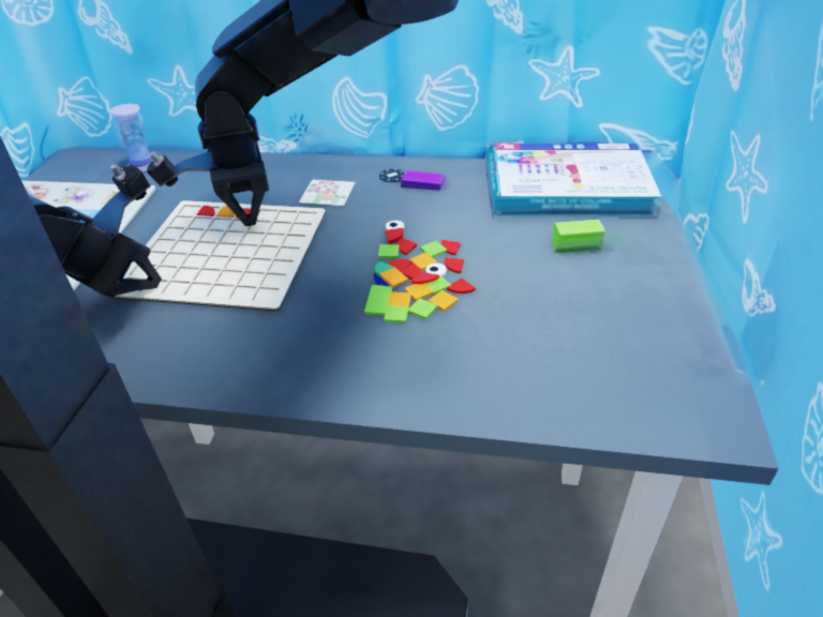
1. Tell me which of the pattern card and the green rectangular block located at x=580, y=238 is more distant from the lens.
pattern card
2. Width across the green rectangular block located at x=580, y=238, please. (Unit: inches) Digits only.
1.6
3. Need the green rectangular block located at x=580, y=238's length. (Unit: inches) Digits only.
2.5
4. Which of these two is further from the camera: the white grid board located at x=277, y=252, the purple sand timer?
purple sand timer
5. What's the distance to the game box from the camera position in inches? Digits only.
36.0
